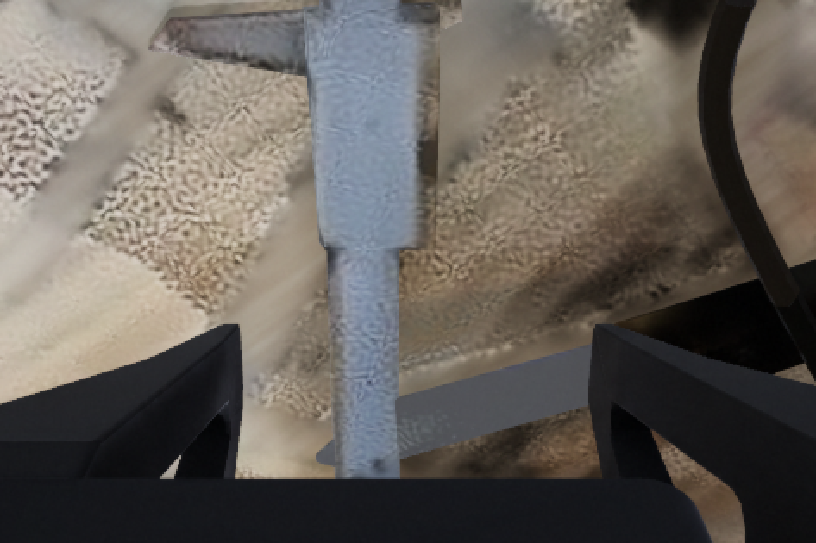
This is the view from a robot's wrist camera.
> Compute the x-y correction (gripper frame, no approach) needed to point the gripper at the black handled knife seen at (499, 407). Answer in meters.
Right: 0.027 m, then down: 0.070 m.
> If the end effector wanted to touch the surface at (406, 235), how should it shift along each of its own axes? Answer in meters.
Right: 0.002 m, then down: 0.020 m, then forward: 0.092 m.
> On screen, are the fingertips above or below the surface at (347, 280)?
Below.
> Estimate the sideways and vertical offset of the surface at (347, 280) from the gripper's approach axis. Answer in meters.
Left: 0.013 m, then down: 0.032 m.
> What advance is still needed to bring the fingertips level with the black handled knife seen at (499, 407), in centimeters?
9.1 cm.
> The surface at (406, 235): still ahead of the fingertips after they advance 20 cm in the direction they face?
No.
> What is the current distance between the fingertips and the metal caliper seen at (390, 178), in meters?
0.092 m.
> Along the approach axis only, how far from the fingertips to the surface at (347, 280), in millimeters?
92 mm.
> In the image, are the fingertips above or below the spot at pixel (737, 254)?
Below.
